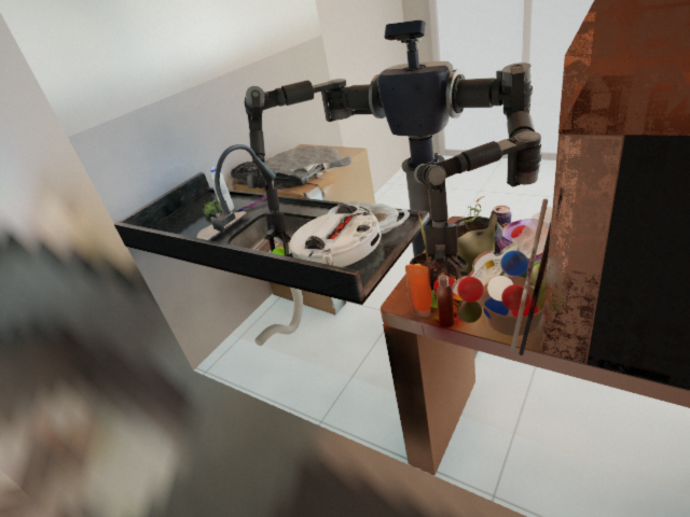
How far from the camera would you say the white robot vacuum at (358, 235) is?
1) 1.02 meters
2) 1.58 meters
2) 1.58 meters

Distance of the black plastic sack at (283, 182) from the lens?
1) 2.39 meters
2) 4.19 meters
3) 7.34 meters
1) 2.39 meters

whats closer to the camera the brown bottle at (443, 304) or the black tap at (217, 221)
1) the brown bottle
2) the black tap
1) the brown bottle

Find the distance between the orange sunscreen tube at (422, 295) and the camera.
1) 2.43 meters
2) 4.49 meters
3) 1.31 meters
3) 1.31 meters

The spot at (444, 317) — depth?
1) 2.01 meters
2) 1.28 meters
2) 1.28 meters

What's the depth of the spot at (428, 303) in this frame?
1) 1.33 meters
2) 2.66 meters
1) 1.33 meters

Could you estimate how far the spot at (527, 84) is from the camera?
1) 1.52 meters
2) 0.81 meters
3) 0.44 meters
1) 1.52 meters

